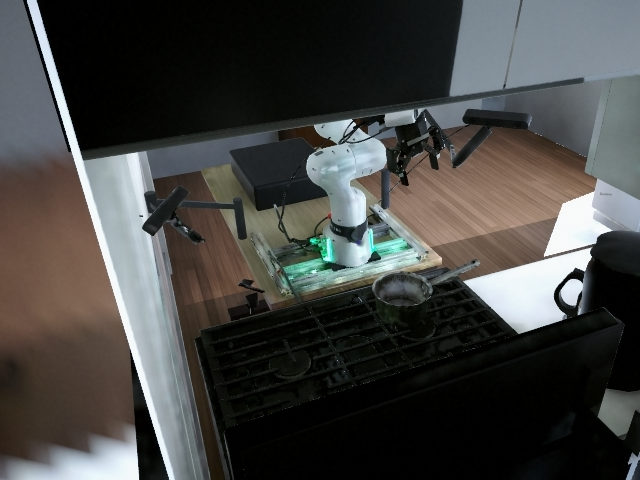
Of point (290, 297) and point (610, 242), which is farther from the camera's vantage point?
point (290, 297)

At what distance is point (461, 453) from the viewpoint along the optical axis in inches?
40.97

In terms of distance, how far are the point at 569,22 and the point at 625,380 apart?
93.8 cm

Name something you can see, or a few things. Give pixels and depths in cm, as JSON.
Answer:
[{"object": "stove grate", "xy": [508, 331], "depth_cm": 138.6}, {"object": "silver pot", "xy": [394, 292], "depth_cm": 151.5}]

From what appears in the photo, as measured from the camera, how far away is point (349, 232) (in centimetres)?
170.6

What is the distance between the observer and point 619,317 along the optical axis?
115.3 centimetres

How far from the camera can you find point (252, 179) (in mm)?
2210

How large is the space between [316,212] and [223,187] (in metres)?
0.493

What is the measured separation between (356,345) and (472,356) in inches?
17.32

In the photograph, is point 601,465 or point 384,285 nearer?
point 601,465

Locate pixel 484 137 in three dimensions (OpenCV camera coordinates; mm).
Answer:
(439, -274, 1469)

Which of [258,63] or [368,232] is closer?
[258,63]

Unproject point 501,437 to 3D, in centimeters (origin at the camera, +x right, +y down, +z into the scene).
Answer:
(35.1, 38.2, 106.3)

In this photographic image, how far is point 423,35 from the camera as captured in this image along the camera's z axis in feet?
1.771

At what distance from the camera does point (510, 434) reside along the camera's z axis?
3.508 ft

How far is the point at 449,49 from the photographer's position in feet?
1.824

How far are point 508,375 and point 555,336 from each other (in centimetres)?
11.9

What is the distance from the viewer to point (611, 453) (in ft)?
3.893
